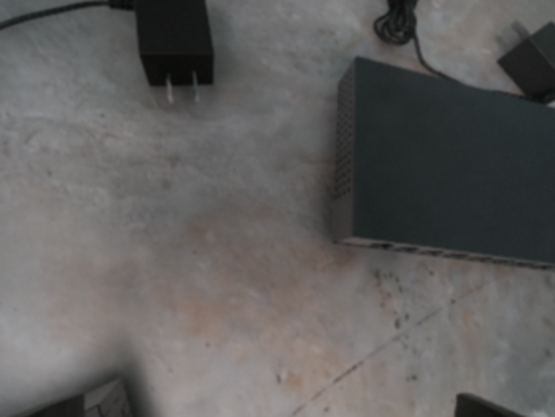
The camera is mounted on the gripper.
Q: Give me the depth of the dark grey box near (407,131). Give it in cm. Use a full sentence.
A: The distance between the lens and the dark grey box near (407,131) is 14.7 cm.
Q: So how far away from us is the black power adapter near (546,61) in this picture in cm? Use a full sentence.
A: The estimated depth of the black power adapter near (546,61) from the camera is 19.3 cm.
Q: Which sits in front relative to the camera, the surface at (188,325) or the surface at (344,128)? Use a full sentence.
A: The surface at (188,325) and the surface at (344,128) differ in depth, and the closer of them is the surface at (188,325).
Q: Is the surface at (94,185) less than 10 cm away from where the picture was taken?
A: No.
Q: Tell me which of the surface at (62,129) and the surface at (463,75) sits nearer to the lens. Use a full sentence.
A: Between the surface at (463,75) and the surface at (62,129), the nearer to the camera turns out to be the surface at (62,129).
